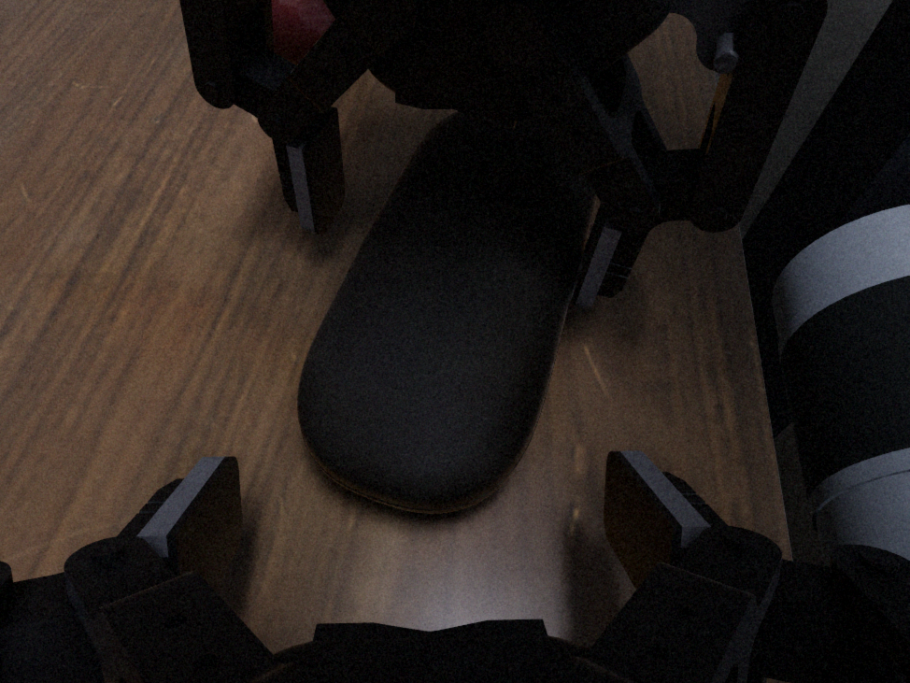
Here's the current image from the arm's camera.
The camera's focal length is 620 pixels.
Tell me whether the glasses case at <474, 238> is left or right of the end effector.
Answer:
right
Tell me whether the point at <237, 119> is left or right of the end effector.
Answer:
left
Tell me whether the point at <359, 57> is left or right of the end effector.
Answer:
left
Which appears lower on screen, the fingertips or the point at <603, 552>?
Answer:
the point at <603, 552>
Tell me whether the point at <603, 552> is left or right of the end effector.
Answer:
right
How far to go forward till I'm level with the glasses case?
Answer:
0.05 m
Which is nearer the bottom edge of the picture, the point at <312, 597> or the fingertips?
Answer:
the point at <312, 597>
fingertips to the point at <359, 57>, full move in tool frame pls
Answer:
0.01 m to the left; 0.10 m up; 0.01 m forward
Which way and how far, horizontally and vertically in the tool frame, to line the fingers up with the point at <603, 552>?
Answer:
0.05 m to the right; 0.03 m down
